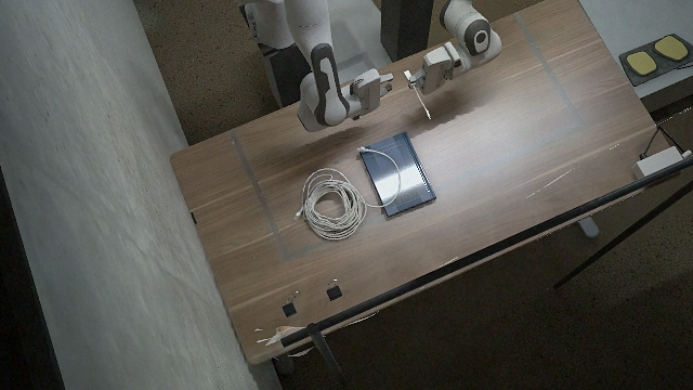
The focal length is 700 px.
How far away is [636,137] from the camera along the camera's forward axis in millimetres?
2233

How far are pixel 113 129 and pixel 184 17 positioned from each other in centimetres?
205.8

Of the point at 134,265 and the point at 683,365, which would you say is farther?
the point at 683,365

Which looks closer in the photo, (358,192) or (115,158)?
(115,158)

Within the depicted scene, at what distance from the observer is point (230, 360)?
1795mm

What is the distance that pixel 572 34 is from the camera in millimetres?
2355

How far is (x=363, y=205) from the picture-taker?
2190 mm

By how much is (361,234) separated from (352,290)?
17.6 centimetres

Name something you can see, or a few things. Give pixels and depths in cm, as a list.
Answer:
- blue book (412, 171): 219.7 cm

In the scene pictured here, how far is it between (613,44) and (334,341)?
5.608 ft

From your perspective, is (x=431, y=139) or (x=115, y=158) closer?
(x=115, y=158)

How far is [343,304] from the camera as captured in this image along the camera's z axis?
2095 millimetres

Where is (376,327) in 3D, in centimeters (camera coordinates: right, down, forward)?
(12.4, 55.1, 291.9)

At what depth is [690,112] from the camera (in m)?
3.177

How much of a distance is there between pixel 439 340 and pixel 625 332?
76.3cm

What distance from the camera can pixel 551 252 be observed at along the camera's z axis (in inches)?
117.89

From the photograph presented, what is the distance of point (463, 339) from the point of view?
9.489 feet

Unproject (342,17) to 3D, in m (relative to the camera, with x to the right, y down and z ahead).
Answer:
(-0.016, -0.750, 2.977)
